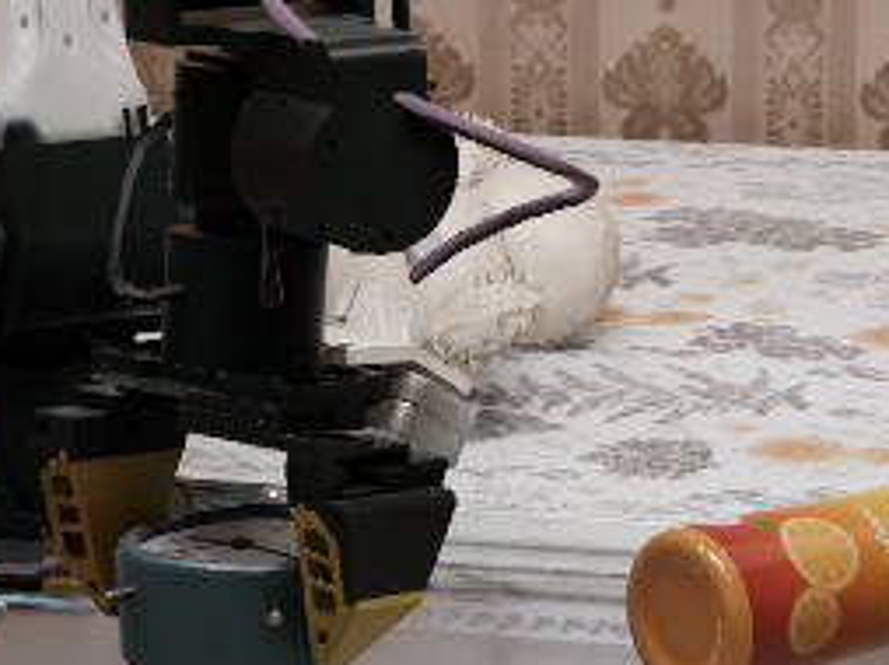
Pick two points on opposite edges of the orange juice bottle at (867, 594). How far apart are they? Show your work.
Actual span ≈ 5.5 cm
Edges: (843, 497), (881, 650)
Span in the image = √((881 - 843)² + (650 - 497)²) = 158 px
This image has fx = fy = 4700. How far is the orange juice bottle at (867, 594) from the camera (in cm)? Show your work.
Distance from the camera = focal length × actual span / span in the image = 4700 × 5.5 / 158 = 163.6 cm
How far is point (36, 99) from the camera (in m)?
1.750
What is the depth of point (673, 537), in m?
1.610
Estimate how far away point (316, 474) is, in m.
1.589
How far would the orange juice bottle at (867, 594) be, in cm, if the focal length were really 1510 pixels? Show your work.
Distance from the camera = focal length × actual span / span in the image = 1510 × 5.5 / 158 = 52.6 cm
